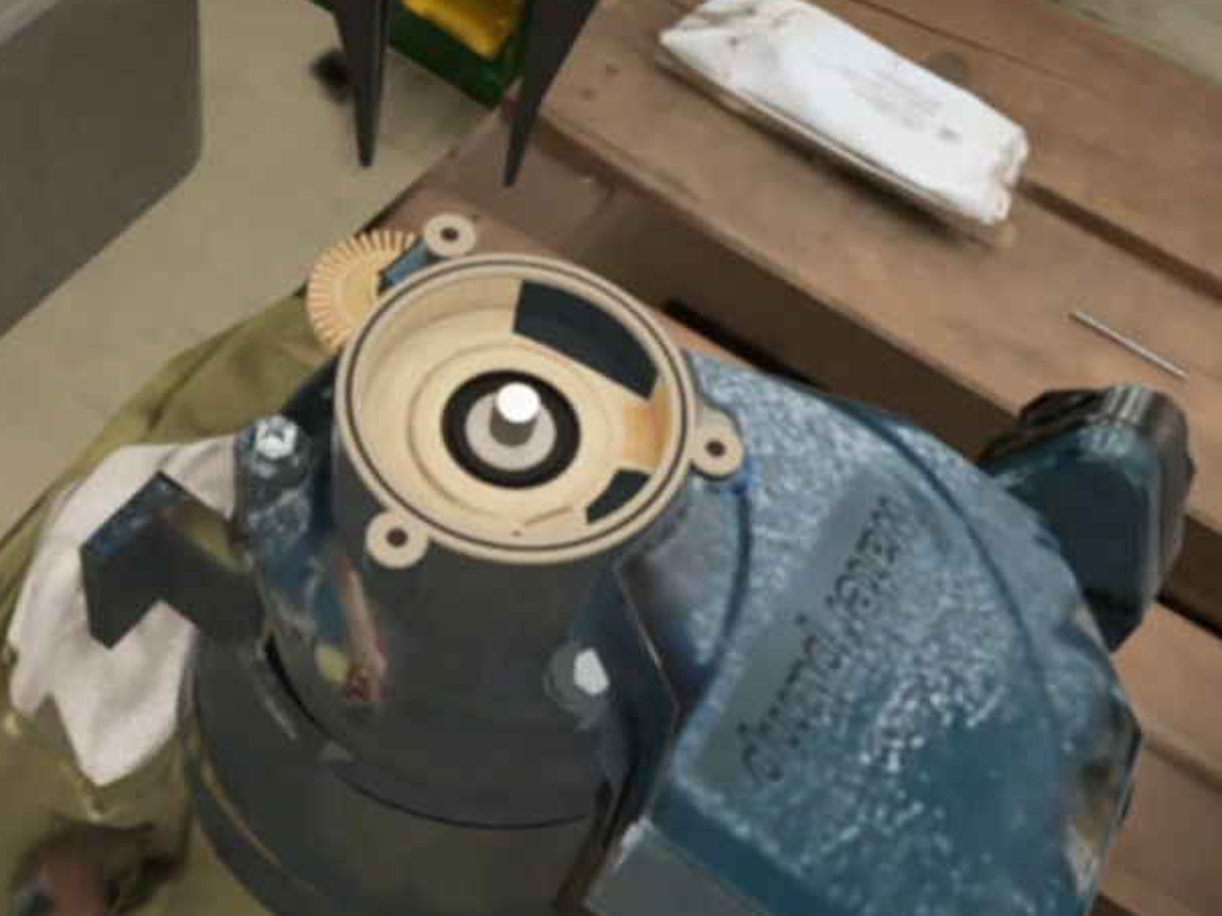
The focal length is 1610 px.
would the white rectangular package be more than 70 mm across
no
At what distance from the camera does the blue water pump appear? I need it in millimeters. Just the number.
324
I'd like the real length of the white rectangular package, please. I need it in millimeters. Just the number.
149
